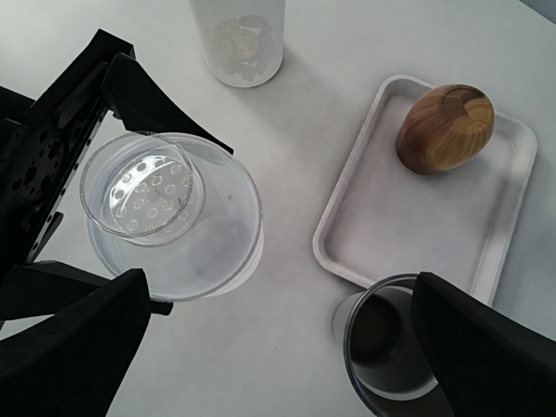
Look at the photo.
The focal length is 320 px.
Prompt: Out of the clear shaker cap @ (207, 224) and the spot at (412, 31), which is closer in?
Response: clear shaker cap @ (207, 224)

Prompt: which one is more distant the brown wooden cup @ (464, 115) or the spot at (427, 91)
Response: spot at (427, 91)

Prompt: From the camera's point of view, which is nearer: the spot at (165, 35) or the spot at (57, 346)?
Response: spot at (57, 346)

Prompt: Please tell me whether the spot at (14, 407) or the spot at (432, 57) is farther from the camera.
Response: spot at (432, 57)

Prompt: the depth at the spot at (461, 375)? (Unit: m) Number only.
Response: 0.091

